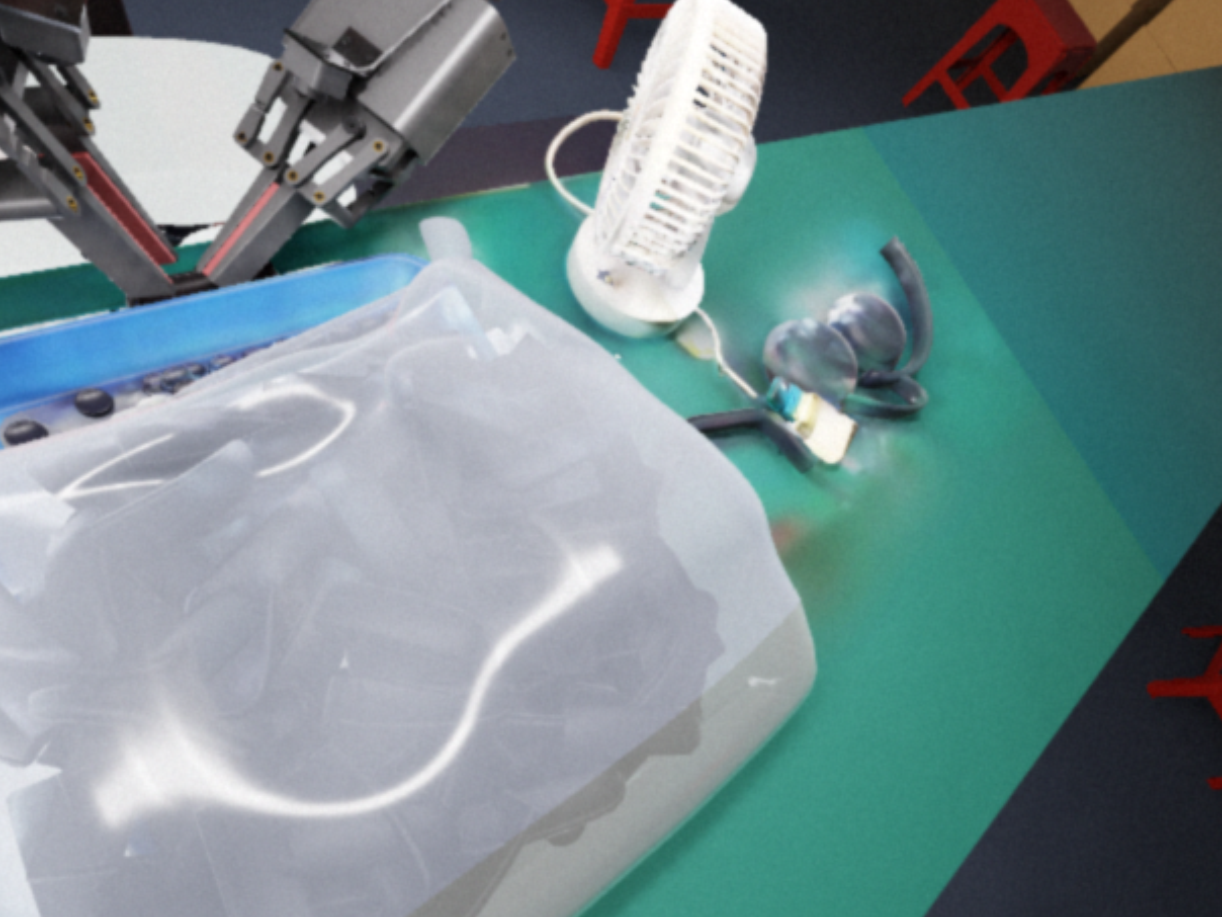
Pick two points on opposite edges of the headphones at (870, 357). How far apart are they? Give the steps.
Physical span ≈ 13.6 cm
Edges: (831, 306), (914, 414)
Apparent span = √((914 - 831)² + (414 - 306)²) = 136 px
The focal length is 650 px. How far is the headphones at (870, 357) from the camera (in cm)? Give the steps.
Depth = focal length × physical span / apparent span = 650 × 13.6 / 136 = 65.0 cm
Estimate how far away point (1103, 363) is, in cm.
88.6
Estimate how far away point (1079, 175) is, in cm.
105.2
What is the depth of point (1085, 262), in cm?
96.1
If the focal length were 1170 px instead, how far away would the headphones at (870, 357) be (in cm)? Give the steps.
Depth = focal length × physical span / apparent span = 1170 × 13.6 / 136 = 117.0 cm
